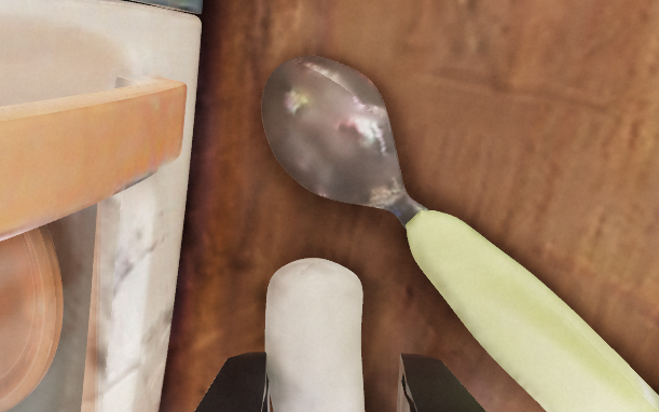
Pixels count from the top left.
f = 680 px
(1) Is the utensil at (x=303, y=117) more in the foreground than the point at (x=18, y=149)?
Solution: No.
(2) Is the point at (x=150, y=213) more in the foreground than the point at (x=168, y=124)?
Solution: No.
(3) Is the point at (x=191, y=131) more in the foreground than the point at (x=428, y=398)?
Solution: No.
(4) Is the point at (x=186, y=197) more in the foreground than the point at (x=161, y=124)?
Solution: No.
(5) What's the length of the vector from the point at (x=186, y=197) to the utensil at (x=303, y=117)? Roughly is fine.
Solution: The Euclidean distance from the point at (x=186, y=197) to the utensil at (x=303, y=117) measures 0.05 m.
